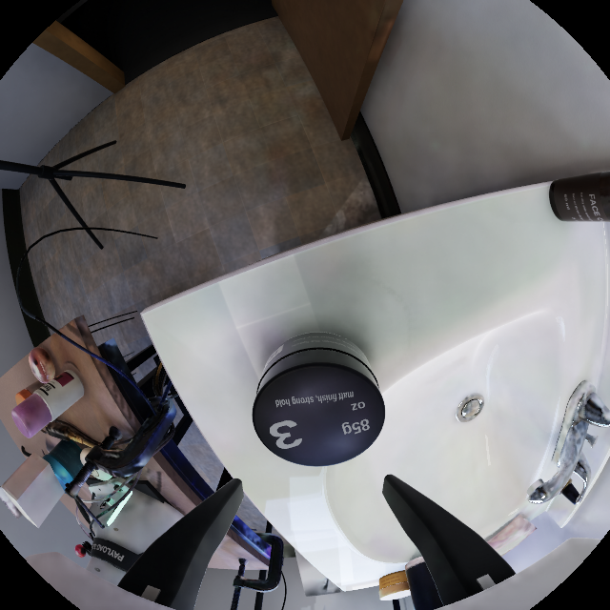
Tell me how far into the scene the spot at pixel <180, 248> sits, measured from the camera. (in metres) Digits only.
1.016
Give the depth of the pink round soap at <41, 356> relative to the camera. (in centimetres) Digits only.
21.1
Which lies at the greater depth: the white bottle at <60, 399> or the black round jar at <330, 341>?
white bottle
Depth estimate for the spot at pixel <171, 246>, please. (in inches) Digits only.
39.9
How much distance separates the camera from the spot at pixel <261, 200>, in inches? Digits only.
38.2
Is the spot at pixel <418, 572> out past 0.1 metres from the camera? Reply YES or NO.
YES
